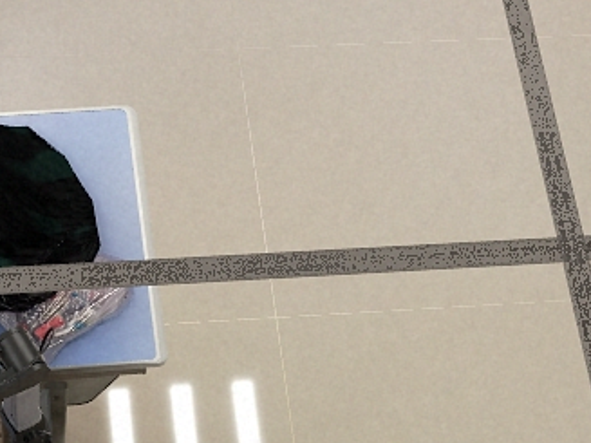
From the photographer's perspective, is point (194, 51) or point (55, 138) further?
point (194, 51)

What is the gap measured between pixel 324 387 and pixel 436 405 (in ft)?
0.905

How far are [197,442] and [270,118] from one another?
0.948 meters

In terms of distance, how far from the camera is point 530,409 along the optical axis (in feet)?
14.864

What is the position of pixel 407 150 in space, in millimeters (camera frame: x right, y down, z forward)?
(293, -184, 4871)

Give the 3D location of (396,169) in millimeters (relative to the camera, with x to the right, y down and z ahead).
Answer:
(263, -136, 4838)

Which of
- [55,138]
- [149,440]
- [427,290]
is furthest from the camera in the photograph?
[427,290]

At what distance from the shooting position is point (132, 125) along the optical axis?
388.7 cm

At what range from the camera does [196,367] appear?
176.13 inches

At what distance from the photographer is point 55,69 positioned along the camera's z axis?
191.49 inches

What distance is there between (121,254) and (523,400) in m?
1.273

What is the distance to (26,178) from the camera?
147.01 inches

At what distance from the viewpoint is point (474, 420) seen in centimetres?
449.6

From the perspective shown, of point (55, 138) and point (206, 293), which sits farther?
point (206, 293)

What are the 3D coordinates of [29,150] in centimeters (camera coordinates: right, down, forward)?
(-54.5, -14.5, 379.3)

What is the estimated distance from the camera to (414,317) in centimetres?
462.1

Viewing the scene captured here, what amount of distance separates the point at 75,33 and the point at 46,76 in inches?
6.33

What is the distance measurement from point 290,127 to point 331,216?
28.3 cm

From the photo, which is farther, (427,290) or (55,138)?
(427,290)

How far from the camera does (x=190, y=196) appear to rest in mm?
4718

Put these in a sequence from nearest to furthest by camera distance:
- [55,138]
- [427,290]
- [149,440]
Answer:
[55,138]
[149,440]
[427,290]

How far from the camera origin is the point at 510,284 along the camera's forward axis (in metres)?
4.703

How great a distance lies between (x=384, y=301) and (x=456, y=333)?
196 millimetres
